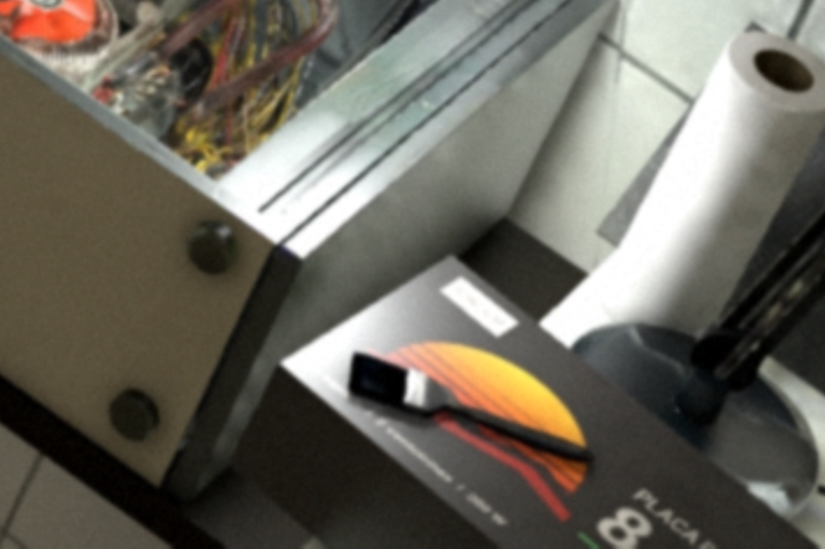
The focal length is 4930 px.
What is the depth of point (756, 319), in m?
2.81
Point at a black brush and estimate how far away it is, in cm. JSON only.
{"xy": [379, 378], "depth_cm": 263.8}
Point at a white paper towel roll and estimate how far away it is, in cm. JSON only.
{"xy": [754, 108], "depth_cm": 278.3}
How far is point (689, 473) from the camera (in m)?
2.67
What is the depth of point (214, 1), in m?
2.95
